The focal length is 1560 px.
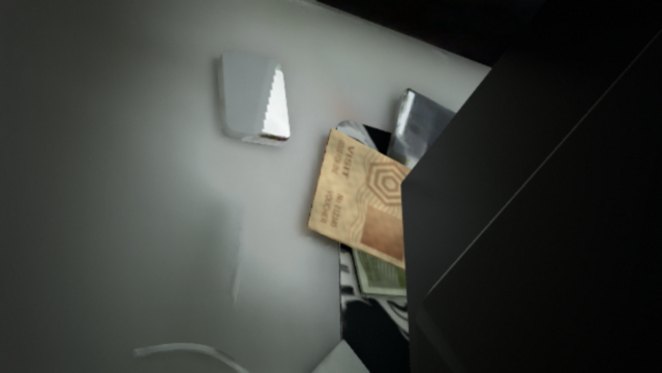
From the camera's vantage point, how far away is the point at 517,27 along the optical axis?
97.0 cm

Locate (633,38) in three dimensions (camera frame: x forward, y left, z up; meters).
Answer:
(0.597, -0.116, 0.056)

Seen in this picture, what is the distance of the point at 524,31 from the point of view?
68.7cm

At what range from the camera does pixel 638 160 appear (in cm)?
51.1

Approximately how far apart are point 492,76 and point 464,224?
0.070m

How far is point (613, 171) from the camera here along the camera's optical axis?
1.718 feet

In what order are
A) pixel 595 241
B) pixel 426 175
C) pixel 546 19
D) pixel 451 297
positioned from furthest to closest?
pixel 426 175
pixel 546 19
pixel 451 297
pixel 595 241

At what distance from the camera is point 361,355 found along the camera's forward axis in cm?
80.2

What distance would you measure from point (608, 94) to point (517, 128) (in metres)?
0.127

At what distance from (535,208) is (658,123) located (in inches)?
2.95

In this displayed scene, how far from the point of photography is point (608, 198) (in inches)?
20.54

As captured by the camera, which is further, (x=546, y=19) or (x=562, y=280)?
(x=546, y=19)

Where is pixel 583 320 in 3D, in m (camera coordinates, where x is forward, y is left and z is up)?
(0.515, -0.083, -0.044)

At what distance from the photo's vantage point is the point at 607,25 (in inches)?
24.38

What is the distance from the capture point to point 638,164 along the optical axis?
0.510 metres

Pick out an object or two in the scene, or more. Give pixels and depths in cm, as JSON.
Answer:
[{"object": "green banknote", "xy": [392, 278], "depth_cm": 83.9}, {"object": "white rounded block", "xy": [257, 94], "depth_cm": 87.4}]

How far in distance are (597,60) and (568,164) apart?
8.0 cm

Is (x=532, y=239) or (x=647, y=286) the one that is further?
(x=532, y=239)
